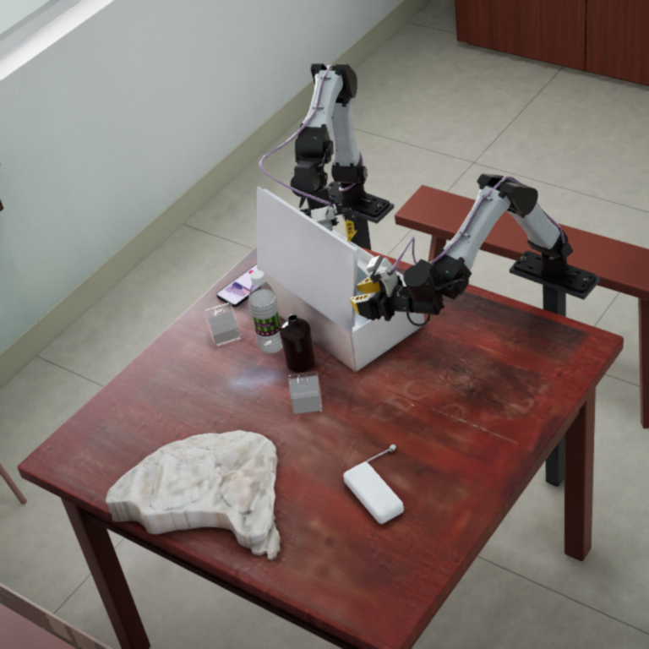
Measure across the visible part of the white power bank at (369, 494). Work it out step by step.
True span ≈ 6.5 cm
Opposite edges: (361, 502), (385, 482)
Span in the image = √((385 - 361)² + (502 - 482)²) = 31 px
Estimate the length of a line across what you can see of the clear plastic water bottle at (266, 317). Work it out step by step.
True span ≈ 6.0 cm
Opposite edges: (253, 320), (278, 315)
Span in the image = √((278 - 253)² + (320 - 315)²) = 25 px
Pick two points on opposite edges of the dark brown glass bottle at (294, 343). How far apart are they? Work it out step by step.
True span ≈ 7.2 cm
Opposite edges: (282, 346), (312, 340)
Span in the image = √((312 - 282)² + (346 - 340)²) = 31 px
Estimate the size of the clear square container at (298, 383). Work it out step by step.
True span ≈ 9.6 cm
Opposite edges: (302, 372), (308, 413)
Span in the image = √((308 - 302)² + (413 - 372)²) = 41 px
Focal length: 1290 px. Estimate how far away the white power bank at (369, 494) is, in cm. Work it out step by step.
Depth = focal length × true span / span in the image = 1290 × 6.5 / 31 = 270.5 cm
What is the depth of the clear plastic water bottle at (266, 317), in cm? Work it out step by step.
Depth = focal length × true span / span in the image = 1290 × 6.0 / 25 = 309.6 cm
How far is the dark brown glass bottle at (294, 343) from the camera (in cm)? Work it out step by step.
Depth = focal length × true span / span in the image = 1290 × 7.2 / 31 = 299.6 cm
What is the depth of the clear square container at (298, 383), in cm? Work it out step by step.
Depth = focal length × true span / span in the image = 1290 × 9.6 / 41 = 302.0 cm
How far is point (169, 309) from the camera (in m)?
4.485
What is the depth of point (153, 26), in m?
4.368
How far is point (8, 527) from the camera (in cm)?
383.9
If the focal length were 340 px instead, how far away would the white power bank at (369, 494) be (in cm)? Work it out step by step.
Depth = focal length × true span / span in the image = 340 × 6.5 / 31 = 71.3 cm
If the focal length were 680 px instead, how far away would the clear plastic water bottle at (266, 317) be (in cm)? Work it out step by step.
Depth = focal length × true span / span in the image = 680 × 6.0 / 25 = 163.2 cm
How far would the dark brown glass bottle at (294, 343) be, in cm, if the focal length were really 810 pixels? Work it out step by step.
Depth = focal length × true span / span in the image = 810 × 7.2 / 31 = 188.1 cm
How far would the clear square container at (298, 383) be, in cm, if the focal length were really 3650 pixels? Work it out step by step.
Depth = focal length × true span / span in the image = 3650 × 9.6 / 41 = 854.6 cm
